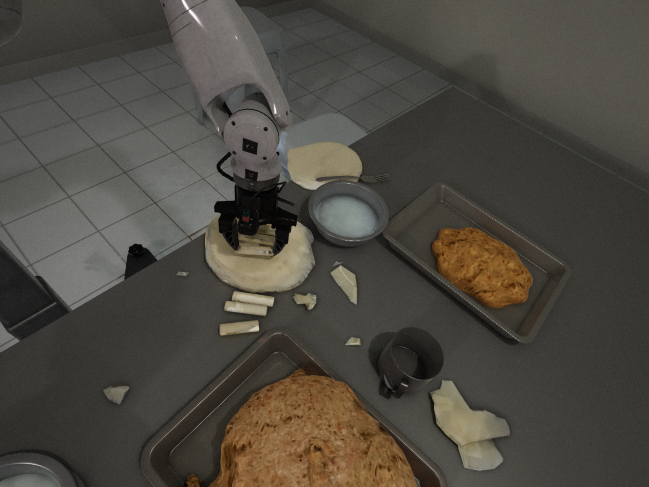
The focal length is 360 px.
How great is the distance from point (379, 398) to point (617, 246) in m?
0.817

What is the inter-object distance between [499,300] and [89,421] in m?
0.797

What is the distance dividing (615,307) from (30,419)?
46.40 inches

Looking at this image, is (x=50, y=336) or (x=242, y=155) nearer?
(x=242, y=155)

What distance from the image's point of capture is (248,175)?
0.546 metres

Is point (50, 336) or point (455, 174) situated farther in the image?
point (455, 174)

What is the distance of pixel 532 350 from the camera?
0.740 metres

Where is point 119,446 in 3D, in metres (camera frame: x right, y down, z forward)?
(-0.311, 0.308, 0.542)

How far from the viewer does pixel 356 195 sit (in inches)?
34.91

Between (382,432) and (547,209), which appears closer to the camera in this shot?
(382,432)

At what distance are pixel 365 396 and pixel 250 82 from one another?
54.1 cm

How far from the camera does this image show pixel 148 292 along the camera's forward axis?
0.699 meters

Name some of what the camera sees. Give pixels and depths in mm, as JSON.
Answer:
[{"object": "steel tray", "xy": [402, 237], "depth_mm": 875}, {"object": "steel mug", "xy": [405, 368], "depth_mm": 676}, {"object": "cream cylinder", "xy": [254, 250], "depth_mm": 706}]

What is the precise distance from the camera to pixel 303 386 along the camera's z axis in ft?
1.810

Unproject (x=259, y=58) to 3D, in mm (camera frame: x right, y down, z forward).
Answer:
(-86, -247, 476)

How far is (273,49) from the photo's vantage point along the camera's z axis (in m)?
1.930

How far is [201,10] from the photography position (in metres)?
0.436

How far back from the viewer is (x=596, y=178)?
1149 millimetres
